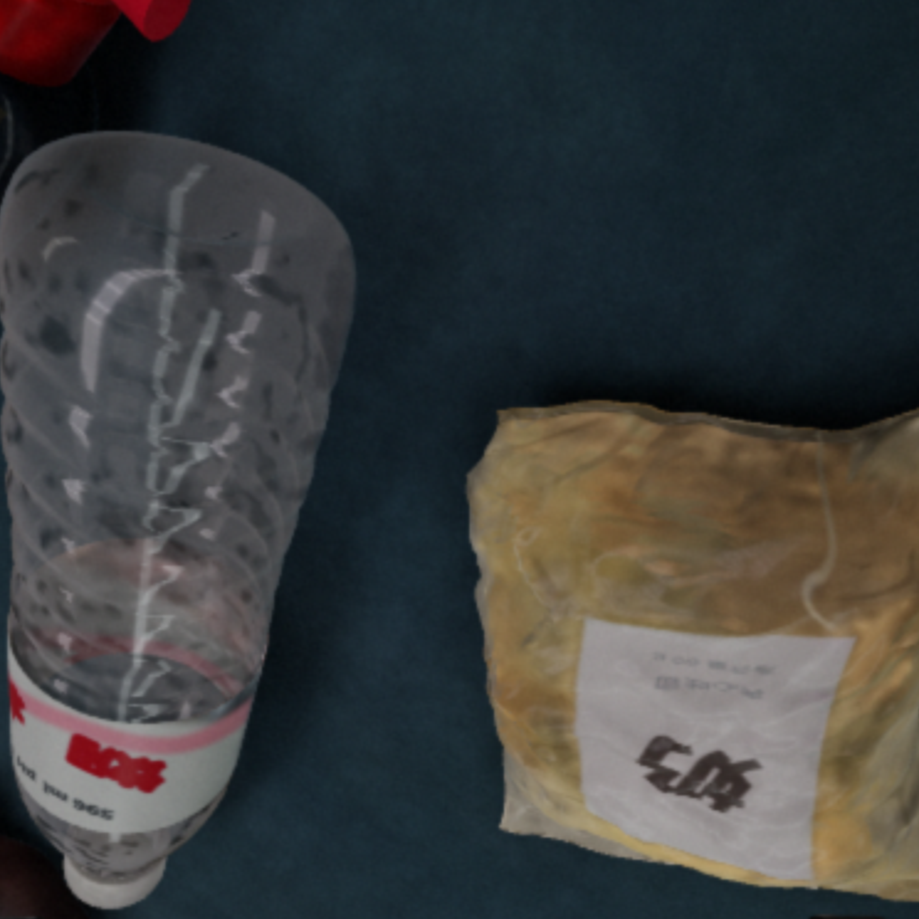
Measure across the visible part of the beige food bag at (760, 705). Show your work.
Real span ≈ 9.2 cm
Endpoints: (746, 422), (770, 886)
Span in the image = √((770 − 746)² + (886 − 422)²) = 465 px
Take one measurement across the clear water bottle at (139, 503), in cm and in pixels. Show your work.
Real span ≈ 5.5 cm
Endpoints: (10, 507), (303, 500)
Span in the image = √((303 − 10)² + (507 − 500)²) = 293 px
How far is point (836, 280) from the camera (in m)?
0.15
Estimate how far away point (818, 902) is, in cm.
23.0
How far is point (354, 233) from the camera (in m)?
0.17
